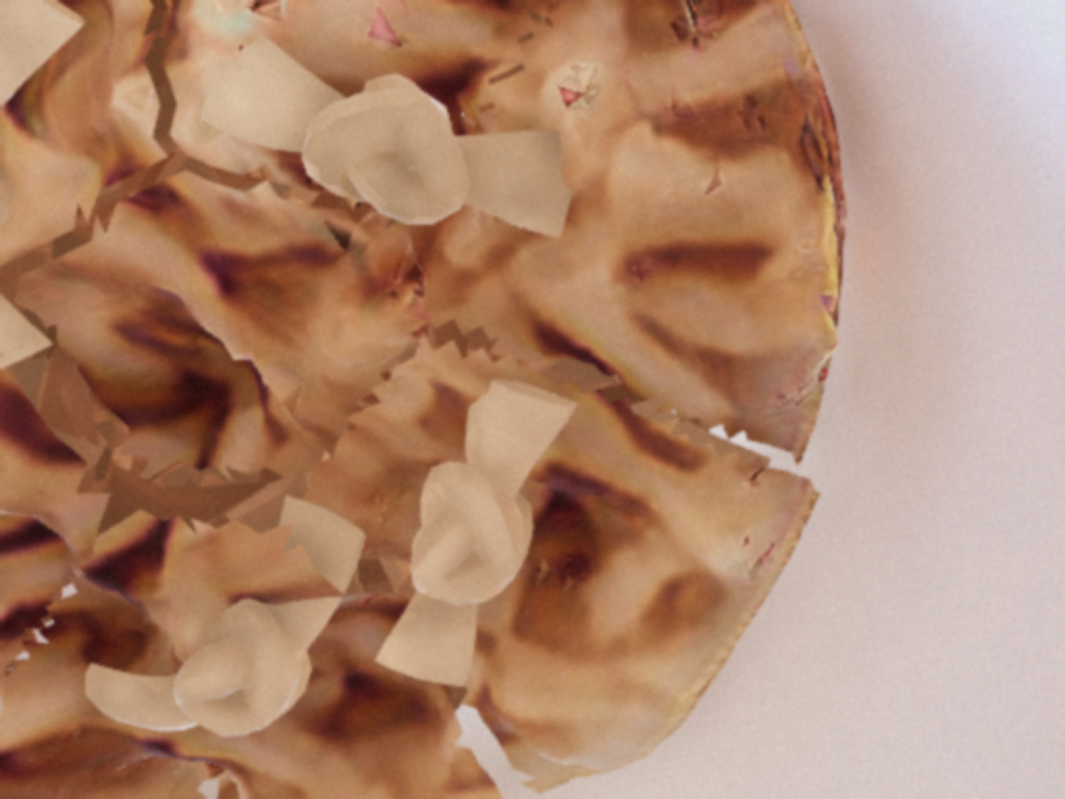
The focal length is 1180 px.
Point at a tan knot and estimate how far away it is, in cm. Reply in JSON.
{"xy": [408, 175], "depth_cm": 20.9}
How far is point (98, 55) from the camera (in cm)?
22.1
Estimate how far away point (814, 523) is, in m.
0.254
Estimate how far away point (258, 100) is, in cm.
21.0
